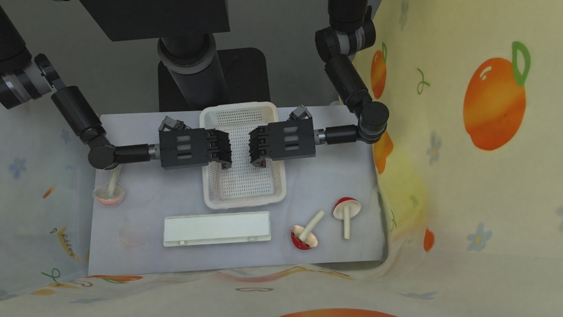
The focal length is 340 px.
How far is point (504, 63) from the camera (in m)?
0.56
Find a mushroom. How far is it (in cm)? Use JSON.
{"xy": [116, 190], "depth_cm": 115.4}
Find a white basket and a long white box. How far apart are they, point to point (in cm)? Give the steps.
White basket: at (243, 200), depth ≈ 112.8 cm
Long white box: at (216, 225), depth ≈ 109.3 cm
Offset across the image ≈ 11.4 cm
Depth offset = 112.8 − 109.3 = 3.5 cm
Distance = √(offset across the image² + depth offset²) = √(11.4² + 3.5²) = 11.9 cm
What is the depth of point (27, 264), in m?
1.01
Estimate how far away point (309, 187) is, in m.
1.22
